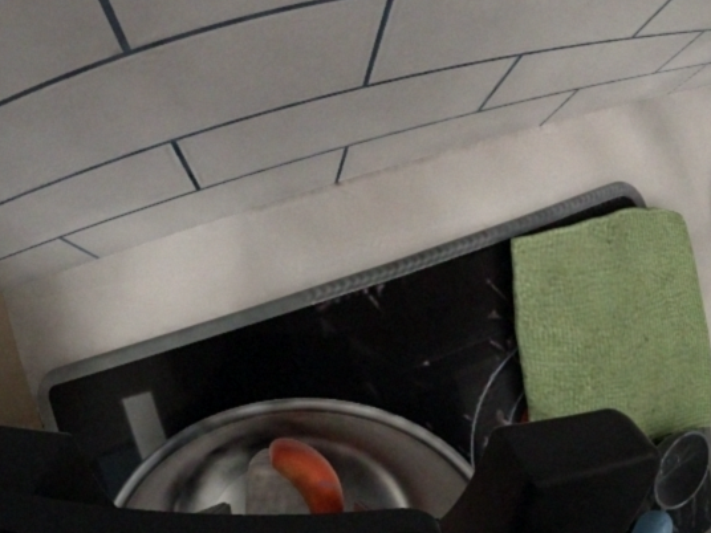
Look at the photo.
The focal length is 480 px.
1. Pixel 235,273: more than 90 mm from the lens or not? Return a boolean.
True
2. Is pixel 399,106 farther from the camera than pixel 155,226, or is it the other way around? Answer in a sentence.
Of the two, pixel 399,106 and pixel 155,226, the farther is pixel 155,226.
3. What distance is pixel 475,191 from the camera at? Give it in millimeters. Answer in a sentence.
Relative to the camera, pixel 475,191 sits at a depth of 195 mm.
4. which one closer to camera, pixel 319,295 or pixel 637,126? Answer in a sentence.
For pixel 319,295 versus pixel 637,126, closer to the camera is pixel 319,295.
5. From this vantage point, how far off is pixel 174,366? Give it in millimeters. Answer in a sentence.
Pixel 174,366 has a depth from the camera of 164 mm.
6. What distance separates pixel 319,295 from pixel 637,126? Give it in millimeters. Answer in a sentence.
Between pixel 319,295 and pixel 637,126, the distance is 184 mm.
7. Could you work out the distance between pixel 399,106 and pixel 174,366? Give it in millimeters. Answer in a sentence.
Pixel 399,106 and pixel 174,366 are 117 mm apart.
